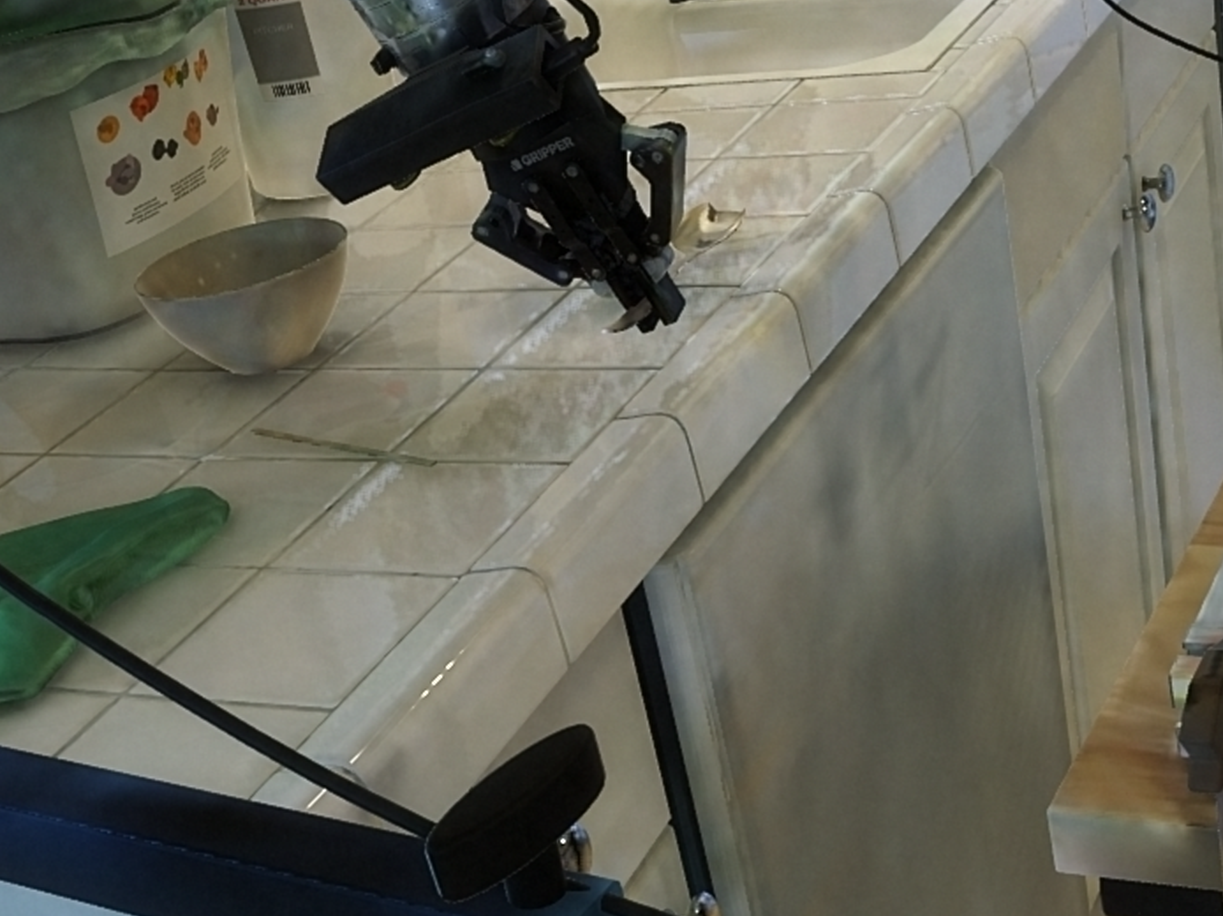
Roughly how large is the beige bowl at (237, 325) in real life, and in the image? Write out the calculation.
True span ≈ 10.8 cm
Edge pixels: (158, 323), (345, 276)
Span in pixels = √((345 − 158)² + (323 − 276)²) = 193 px
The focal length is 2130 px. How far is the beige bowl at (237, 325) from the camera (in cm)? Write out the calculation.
Distance = focal length × true span ÷ span in pixels = 2130 × 10.8 ÷ 193 = 119.2 cm
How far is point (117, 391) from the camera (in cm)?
125.6
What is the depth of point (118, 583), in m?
1.011
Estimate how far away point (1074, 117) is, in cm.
176.1
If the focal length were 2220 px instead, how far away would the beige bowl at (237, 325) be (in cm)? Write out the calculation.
Distance = focal length × true span ÷ span in pixels = 2220 × 10.8 ÷ 193 = 124.2 cm
